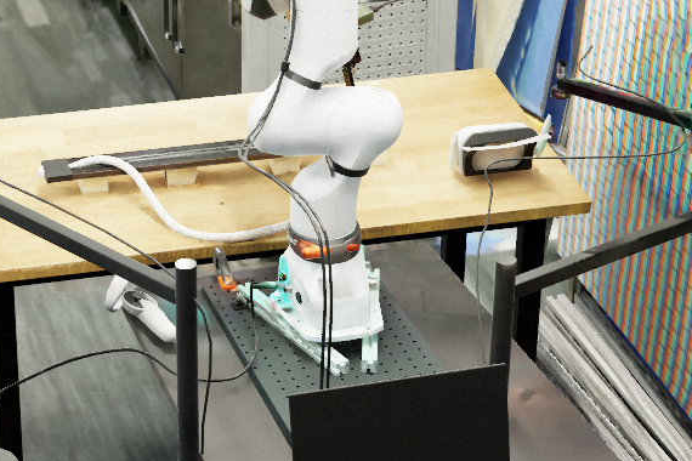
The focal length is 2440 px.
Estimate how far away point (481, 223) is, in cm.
457.1
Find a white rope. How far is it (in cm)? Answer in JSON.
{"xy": [260, 233], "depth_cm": 447.6}
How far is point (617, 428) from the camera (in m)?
5.164
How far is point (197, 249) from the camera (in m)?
4.454
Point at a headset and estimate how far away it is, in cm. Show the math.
Pixel: (506, 143)
Opposite edges: (449, 154), (547, 139)
Span in pixels = √((547 − 449)² + (154 − 139)²) = 99 px
Physical span ≈ 19.1 cm
Distance = focal length × physical span / span in pixels = 2440 × 19.1 / 99 = 470.7 cm
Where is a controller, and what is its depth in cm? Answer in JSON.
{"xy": [132, 303], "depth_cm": 421.1}
